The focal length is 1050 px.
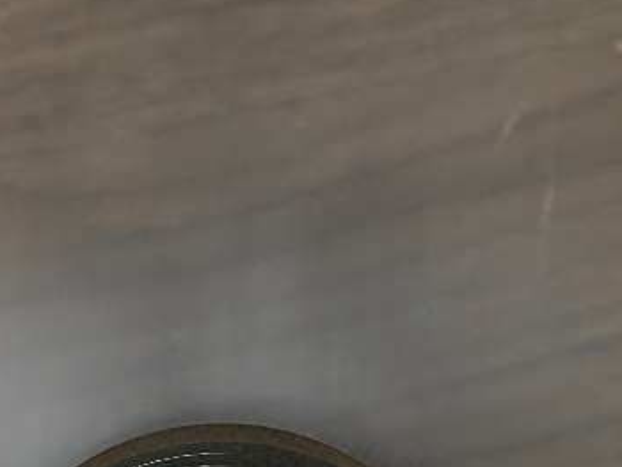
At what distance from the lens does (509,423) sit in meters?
0.189

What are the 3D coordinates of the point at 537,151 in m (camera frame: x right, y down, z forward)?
(0.039, -0.014, 0.186)

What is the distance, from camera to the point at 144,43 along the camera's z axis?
0.179 metres

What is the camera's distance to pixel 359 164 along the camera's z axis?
184mm

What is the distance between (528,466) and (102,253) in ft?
0.277

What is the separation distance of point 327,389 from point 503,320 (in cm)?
3.3

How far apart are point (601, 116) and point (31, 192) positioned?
10.0 centimetres

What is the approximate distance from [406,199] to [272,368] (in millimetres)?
38

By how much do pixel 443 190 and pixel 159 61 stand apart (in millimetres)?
54

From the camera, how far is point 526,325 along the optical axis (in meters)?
0.188

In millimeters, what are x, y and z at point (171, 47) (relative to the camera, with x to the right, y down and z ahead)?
(-24, -32, 179)

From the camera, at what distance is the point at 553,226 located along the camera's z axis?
0.615ft

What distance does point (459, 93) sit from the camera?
184 millimetres

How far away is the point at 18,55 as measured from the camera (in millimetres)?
177

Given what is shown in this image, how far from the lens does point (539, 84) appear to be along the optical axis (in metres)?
0.186

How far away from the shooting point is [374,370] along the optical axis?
0.610 ft

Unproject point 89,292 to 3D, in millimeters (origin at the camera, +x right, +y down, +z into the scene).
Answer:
(-39, 10, 181)

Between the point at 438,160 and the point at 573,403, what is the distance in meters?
0.050
